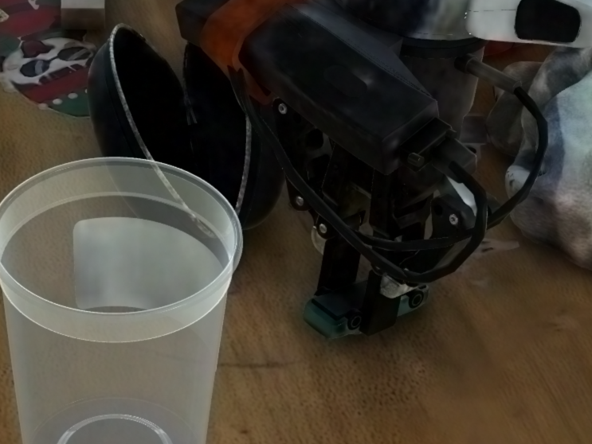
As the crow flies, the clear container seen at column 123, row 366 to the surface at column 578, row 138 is 32 centimetres.
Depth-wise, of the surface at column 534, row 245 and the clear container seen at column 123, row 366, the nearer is the clear container seen at column 123, row 366.
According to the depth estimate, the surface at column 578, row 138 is 168 centimetres from the camera.
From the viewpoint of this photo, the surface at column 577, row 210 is 167 centimetres away.
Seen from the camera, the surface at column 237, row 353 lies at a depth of 163 centimetres.
